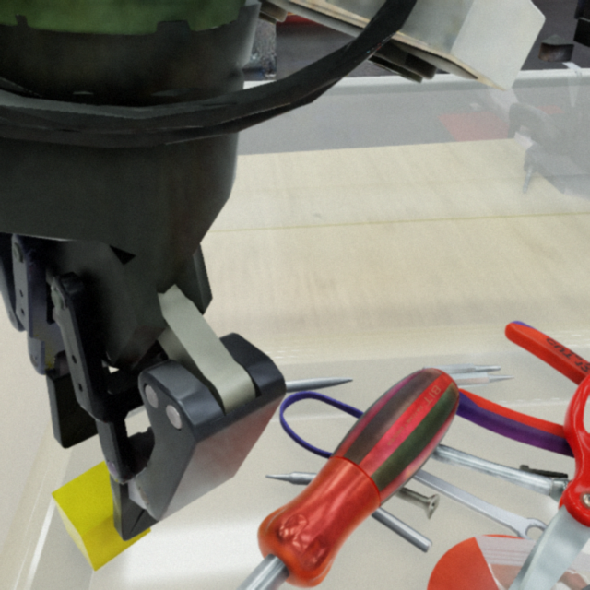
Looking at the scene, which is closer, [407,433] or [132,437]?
[132,437]

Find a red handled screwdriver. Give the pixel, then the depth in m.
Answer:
(318,529), 0.210 m

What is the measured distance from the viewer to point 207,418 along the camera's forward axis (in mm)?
131

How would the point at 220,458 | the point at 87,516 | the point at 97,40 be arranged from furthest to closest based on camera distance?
the point at 87,516 > the point at 220,458 > the point at 97,40

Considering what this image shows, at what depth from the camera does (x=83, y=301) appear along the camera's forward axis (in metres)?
0.155

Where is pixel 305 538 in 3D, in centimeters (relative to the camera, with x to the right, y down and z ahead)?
(0.4, 8.3, 20.6)

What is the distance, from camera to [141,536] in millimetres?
242

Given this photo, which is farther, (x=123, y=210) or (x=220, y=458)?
(x=220, y=458)

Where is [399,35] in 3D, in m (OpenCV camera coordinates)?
(0.025, -0.063, 0.147)

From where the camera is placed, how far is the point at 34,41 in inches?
4.10

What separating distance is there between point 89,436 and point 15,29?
0.177m

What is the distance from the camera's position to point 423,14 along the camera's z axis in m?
0.140

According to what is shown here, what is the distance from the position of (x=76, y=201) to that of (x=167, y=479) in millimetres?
71

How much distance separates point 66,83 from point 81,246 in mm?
52

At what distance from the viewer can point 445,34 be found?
0.139 meters

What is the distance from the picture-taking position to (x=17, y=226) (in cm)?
12.8

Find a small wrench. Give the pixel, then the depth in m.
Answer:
(472, 501), 0.251 m

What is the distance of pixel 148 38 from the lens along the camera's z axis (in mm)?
110

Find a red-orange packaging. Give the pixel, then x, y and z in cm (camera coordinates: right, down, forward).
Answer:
[508, 558], at (7.8, 9.6, 22.2)

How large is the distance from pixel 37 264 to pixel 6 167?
0.055m

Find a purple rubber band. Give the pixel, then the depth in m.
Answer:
[298,396], 0.300 m
